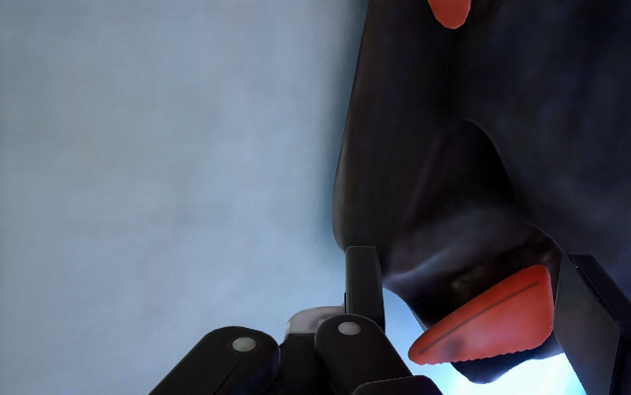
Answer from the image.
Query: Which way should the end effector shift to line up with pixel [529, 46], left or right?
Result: right
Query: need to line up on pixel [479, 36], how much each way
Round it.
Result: 1cm right / 5cm up
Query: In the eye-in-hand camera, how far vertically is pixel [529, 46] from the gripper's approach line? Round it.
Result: 5cm up
